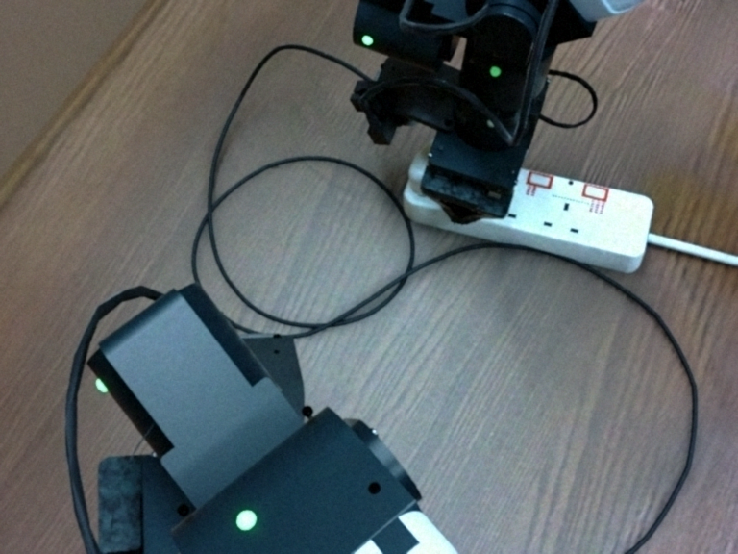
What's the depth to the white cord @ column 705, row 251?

746 millimetres.

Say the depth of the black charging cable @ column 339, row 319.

748 millimetres.

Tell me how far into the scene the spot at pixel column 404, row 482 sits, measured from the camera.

301 millimetres.

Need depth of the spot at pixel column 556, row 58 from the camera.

851 millimetres.

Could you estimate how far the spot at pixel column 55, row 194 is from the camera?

831 millimetres.

